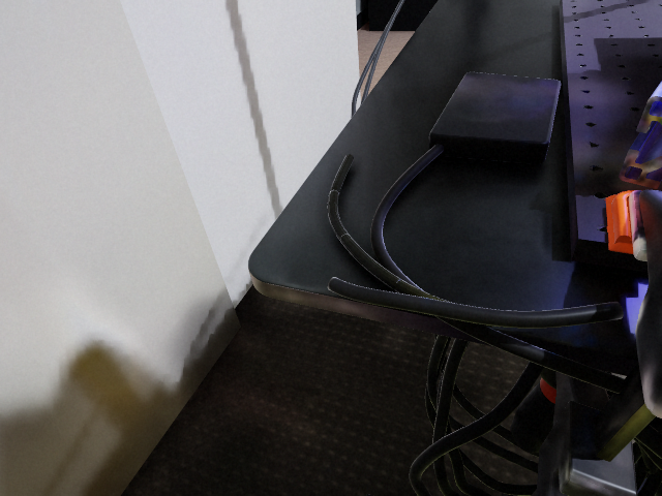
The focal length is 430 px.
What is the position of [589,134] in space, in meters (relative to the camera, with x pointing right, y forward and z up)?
(0.147, 0.243, 0.064)

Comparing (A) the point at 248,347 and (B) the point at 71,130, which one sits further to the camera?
(A) the point at 248,347

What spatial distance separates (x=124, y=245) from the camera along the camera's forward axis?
726 mm

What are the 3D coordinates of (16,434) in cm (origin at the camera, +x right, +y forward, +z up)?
(-44.9, 61.0, -26.6)

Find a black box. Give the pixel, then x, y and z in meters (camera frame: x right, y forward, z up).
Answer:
(502,131), at (0.100, 0.251, 0.068)

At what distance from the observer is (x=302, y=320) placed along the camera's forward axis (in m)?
1.120

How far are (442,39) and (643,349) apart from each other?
39.8 centimetres

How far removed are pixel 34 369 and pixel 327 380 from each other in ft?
1.863

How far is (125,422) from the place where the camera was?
0.804 m

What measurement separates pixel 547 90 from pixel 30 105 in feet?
1.950

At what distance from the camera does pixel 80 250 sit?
65.0cm

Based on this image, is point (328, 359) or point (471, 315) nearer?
point (471, 315)

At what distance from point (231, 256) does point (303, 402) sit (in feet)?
1.352

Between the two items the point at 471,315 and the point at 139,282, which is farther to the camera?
the point at 139,282

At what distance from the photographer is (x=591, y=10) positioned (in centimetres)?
42.8

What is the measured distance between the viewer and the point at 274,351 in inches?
41.50

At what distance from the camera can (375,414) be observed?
906 mm

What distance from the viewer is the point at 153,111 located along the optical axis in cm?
73.0
